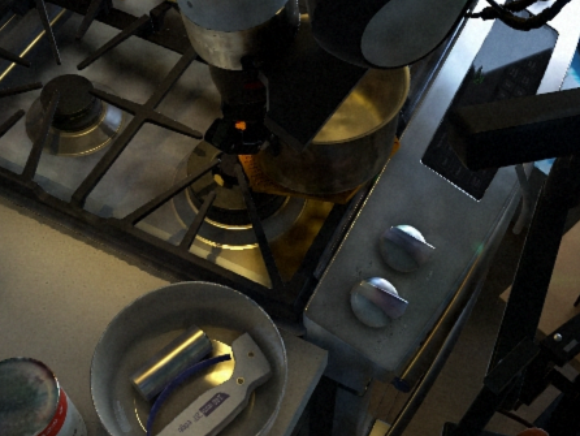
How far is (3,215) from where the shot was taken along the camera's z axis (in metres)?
0.908

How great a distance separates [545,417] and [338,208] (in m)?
0.920

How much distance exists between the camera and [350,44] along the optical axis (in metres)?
0.495

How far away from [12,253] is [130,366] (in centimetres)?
19.6

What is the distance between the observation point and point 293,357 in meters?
0.815

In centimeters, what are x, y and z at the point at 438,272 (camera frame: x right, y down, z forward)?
(15.8, 5.8, 86.7)

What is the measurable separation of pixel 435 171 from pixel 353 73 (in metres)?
0.331

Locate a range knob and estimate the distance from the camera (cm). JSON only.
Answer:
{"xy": [410, 244], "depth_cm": 83.5}

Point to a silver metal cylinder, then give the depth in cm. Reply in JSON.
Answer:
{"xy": [159, 367], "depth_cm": 77.1}

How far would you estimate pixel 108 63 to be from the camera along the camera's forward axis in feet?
3.515

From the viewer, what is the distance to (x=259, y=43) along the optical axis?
0.597 meters

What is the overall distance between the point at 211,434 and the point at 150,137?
402 millimetres

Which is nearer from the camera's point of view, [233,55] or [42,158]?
[233,55]

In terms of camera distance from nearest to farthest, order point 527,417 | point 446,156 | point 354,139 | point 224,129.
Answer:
point 224,129, point 354,139, point 446,156, point 527,417

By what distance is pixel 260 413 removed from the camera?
0.775m

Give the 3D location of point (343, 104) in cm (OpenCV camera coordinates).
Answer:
(6.0, -12.6, 91.2)

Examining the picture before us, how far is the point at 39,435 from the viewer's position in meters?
0.671

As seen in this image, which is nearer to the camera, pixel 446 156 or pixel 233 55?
pixel 233 55

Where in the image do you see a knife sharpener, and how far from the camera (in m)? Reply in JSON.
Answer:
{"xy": [194, 417], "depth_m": 0.757}

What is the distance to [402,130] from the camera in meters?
0.930
